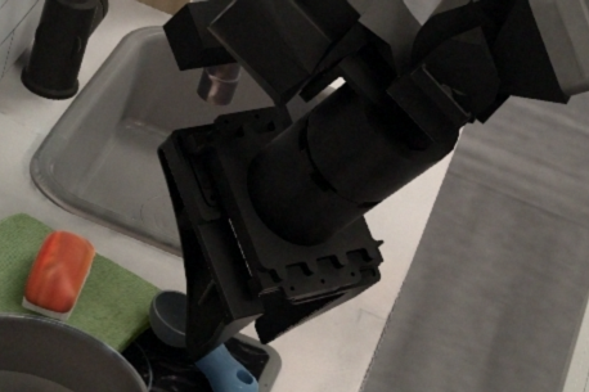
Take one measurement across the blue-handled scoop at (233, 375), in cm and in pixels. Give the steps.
Actual span ≈ 2.1 cm
Edge pixels: (212, 390), (245, 368)
Span in the image = √((245 − 212)² + (390 − 368)²) = 40 px
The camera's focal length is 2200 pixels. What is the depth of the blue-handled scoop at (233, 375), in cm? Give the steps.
Distance from the camera = focal length × actual span / span in the image = 2200 × 2.1 / 40 = 115.5 cm
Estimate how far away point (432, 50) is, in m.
0.984
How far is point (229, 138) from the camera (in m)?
1.110
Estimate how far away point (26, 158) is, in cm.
131.8
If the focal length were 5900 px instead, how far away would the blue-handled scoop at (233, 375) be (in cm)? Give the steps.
Distance from the camera = focal length × actual span / span in the image = 5900 × 2.1 / 40 = 309.8 cm
